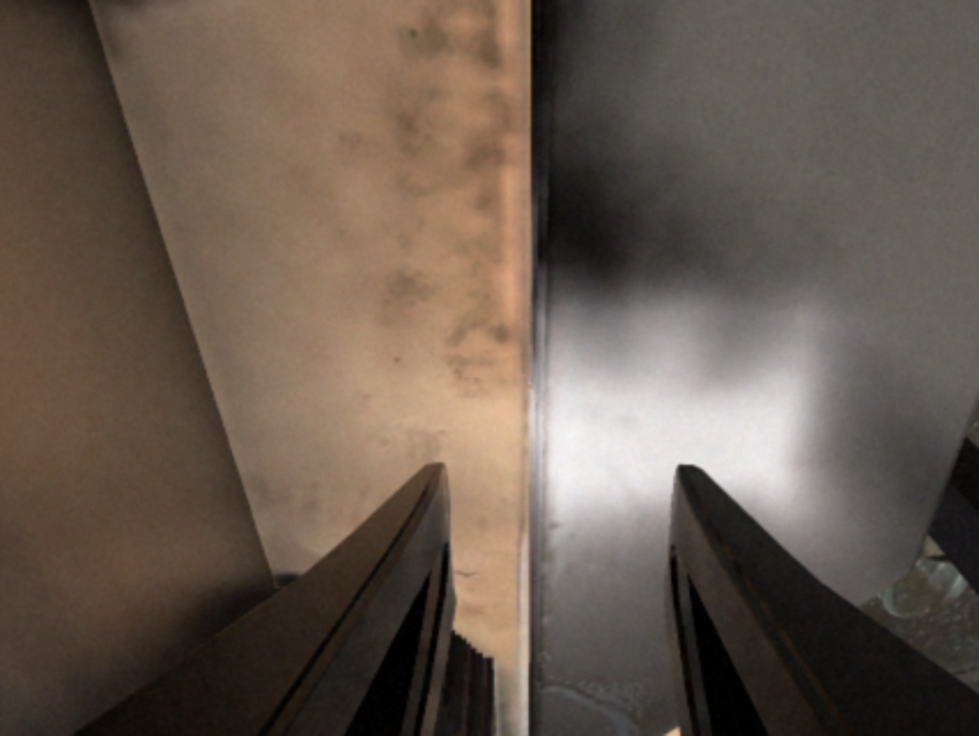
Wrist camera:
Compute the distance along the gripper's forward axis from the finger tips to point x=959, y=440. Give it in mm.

27 millimeters

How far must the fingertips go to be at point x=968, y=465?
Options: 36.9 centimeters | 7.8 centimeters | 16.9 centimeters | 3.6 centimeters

36.9 centimeters

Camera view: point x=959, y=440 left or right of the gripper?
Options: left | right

right

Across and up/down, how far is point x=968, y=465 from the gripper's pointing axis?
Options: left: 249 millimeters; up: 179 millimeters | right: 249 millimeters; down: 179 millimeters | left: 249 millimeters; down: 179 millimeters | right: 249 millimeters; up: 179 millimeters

right: 249 millimeters; down: 179 millimeters

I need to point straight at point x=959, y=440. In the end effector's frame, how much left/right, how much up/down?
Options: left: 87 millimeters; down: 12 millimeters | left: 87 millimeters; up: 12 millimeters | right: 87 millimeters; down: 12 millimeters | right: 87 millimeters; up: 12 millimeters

right: 87 millimeters; down: 12 millimeters

